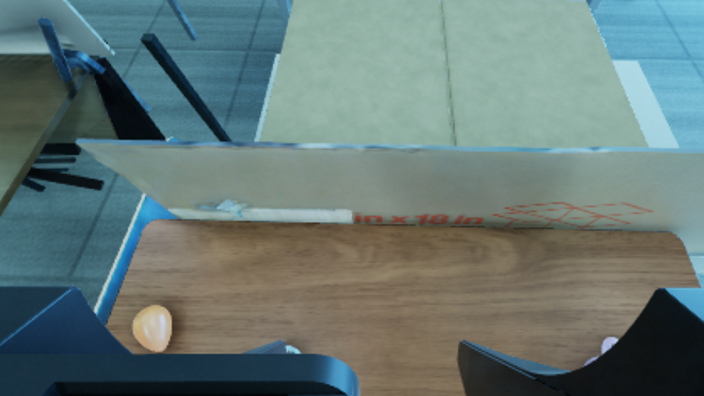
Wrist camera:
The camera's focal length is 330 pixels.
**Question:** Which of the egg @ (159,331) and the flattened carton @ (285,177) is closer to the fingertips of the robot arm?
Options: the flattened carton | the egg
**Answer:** the flattened carton

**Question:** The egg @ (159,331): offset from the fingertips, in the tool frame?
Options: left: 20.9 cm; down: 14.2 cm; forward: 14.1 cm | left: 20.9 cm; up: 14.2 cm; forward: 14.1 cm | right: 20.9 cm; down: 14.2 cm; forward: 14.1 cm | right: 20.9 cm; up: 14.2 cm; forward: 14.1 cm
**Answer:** left: 20.9 cm; down: 14.2 cm; forward: 14.1 cm

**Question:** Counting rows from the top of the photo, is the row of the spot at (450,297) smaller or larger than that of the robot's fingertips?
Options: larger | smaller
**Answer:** smaller

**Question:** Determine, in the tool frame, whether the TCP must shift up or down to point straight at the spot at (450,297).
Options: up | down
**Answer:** down

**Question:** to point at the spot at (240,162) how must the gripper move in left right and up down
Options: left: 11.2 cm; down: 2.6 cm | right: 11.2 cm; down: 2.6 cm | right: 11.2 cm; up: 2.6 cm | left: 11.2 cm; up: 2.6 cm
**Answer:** left: 11.2 cm; up: 2.6 cm

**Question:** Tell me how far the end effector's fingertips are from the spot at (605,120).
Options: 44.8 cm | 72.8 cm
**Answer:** 44.8 cm

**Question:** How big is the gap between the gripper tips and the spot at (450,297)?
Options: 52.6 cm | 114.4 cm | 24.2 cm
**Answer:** 24.2 cm

